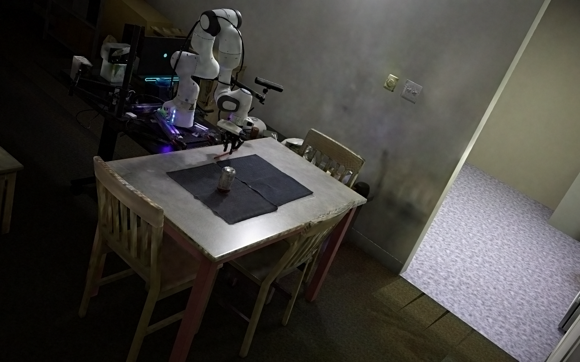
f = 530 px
<question>Who is nearer to the camera, the chair located at (277, 257) or the point at (277, 146)?</question>
<answer>the chair located at (277, 257)</answer>
<question>Who is nearer to the camera, the grey placemat located at (241, 210) or the point at (208, 146)?</question>
<answer>the grey placemat located at (241, 210)</answer>
<question>Who is nearer to the camera, the dark blue cloth located at (286, 190) or the point at (350, 241)?</question>
<answer>the dark blue cloth located at (286, 190)</answer>
<question>Who is nearer to the camera, the point at (308, 250) or the point at (379, 307)?</question>
<answer>the point at (308, 250)</answer>
<question>Who is nearer to the camera, the point at (96, 257) or the point at (463, 123)?</question>
<answer>the point at (96, 257)</answer>
<question>distance the dark blue cloth located at (286, 190) and the chair located at (277, 257)
(in metres) No need to be exact.</question>
<answer>0.3 metres</answer>
<question>how far is the grey placemat located at (241, 210) from the point at (350, 241) in real life
(in metres) No need to be exact.</question>
<answer>1.8 metres</answer>
